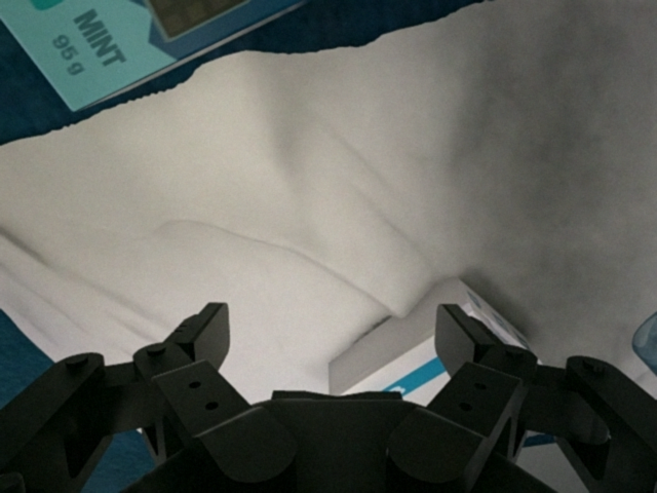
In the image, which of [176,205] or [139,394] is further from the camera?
[176,205]

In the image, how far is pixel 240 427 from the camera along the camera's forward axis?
0.060 meters

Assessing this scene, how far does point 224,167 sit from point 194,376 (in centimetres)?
15.3

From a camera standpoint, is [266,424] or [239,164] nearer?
[266,424]

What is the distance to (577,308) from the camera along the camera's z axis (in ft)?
0.895

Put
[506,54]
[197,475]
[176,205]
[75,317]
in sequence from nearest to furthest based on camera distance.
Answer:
[197,475]
[506,54]
[176,205]
[75,317]

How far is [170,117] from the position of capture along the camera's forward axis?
0.633ft

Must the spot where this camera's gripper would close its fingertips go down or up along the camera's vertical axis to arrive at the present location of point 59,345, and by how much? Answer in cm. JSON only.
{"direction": "down", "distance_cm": 5.0}

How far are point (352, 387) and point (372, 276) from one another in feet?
0.286

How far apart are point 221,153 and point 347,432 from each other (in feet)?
0.573

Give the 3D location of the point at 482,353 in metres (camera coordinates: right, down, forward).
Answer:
(0.047, 0.033, 0.108)

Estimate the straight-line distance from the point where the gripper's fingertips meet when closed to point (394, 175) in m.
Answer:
0.102

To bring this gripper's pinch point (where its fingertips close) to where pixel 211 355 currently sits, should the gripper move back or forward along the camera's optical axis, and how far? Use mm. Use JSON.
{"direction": "back", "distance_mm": 28}

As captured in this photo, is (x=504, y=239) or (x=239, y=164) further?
(x=504, y=239)

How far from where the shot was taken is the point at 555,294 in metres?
0.265

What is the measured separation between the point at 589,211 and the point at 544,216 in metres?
0.028

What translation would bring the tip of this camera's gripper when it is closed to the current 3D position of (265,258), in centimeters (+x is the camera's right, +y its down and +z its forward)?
(-4.7, -2.3, 10.0)

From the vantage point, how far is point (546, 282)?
0.258m

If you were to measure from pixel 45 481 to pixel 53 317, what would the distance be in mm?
254

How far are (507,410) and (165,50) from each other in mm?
158

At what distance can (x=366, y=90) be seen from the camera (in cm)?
18.6

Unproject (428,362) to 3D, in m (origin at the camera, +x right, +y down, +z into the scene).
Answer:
(0.071, 0.082, 0.250)

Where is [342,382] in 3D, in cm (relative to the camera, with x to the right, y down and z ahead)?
(1.1, 10.7, 27.8)

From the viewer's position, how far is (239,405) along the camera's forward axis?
0.070 m

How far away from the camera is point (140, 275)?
0.830 ft

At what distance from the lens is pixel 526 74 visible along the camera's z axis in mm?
183

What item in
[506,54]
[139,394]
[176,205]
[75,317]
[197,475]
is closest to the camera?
[197,475]
